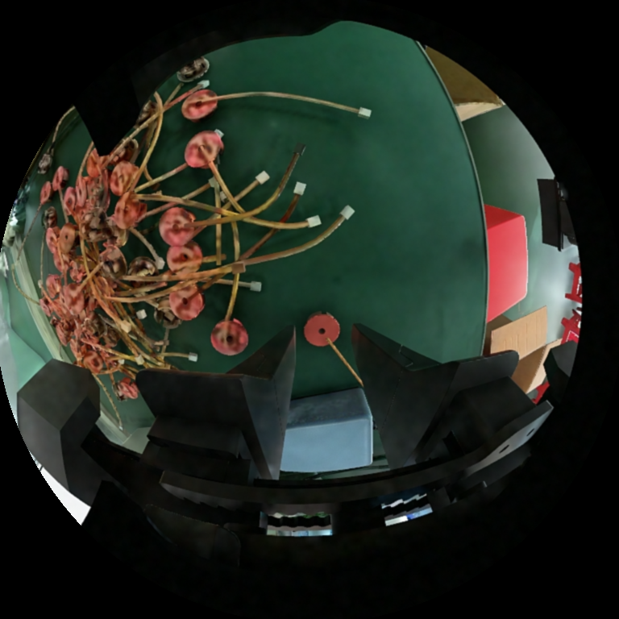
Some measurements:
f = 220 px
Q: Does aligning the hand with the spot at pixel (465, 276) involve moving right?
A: yes
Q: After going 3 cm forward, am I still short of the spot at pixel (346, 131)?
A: no
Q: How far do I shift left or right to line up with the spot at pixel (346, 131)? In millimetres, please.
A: 12 mm right or so.
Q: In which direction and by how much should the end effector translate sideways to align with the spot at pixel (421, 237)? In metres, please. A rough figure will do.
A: 0.06 m right.
